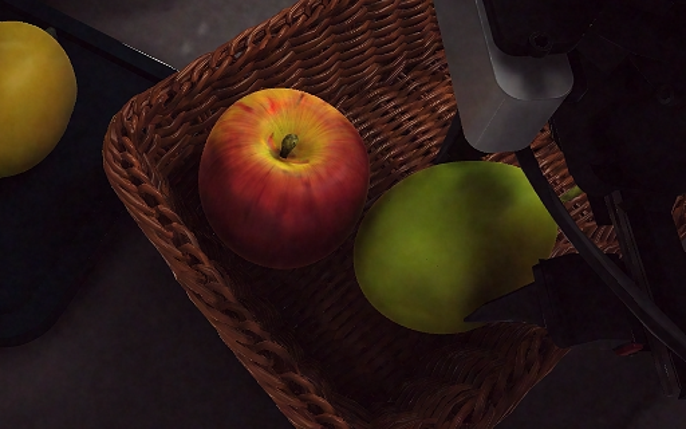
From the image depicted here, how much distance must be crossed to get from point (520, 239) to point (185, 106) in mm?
154

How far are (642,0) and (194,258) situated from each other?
0.189 meters

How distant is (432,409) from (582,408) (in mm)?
100

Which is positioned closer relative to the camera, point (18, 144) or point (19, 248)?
point (18, 144)

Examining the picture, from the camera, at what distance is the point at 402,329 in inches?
13.68

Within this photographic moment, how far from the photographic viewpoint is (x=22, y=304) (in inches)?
13.07

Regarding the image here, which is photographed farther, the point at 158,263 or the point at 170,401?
the point at 158,263

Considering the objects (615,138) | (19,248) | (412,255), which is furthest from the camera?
(19,248)

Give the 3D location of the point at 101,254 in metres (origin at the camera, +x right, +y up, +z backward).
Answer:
(-0.112, -0.018, -0.350)

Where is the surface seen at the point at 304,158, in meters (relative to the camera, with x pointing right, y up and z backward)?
(-0.016, 0.023, -0.308)

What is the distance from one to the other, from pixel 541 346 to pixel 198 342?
0.150 m

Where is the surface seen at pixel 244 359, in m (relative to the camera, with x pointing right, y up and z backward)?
(-0.037, -0.054, -0.281)

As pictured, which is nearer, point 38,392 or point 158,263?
point 38,392

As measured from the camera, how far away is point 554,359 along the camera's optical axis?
297 mm

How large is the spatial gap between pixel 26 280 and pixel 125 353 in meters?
0.055

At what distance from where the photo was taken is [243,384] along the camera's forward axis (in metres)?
0.338

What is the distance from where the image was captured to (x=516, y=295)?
0.865ft

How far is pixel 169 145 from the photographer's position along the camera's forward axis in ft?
1.088

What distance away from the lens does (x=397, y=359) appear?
340mm

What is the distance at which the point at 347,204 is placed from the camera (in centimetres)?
30.4

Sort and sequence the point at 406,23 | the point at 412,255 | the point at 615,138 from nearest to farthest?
the point at 615,138, the point at 412,255, the point at 406,23

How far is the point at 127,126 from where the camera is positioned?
308mm

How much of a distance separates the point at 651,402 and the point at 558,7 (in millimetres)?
265
